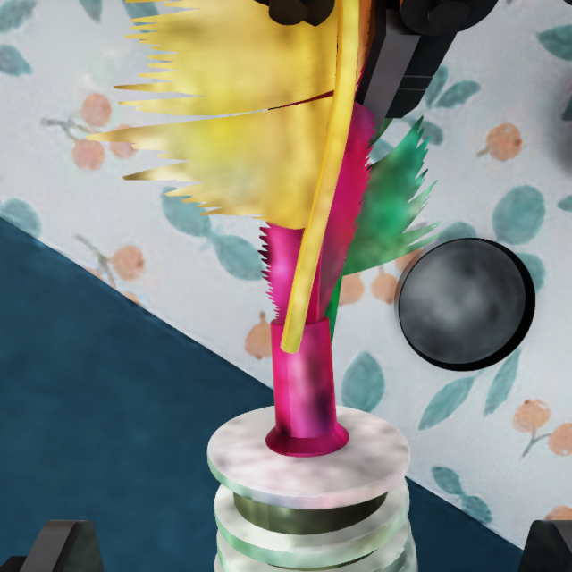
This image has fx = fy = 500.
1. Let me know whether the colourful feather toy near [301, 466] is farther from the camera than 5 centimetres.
yes
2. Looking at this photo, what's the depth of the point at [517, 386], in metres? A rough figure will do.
approximately 0.33 metres
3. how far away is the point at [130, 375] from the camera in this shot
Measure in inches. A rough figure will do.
approximately 13 inches
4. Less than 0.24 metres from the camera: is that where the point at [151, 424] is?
no
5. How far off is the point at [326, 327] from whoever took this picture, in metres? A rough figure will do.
approximately 0.09 metres
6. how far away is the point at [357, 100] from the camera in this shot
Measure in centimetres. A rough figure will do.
approximately 9 centimetres
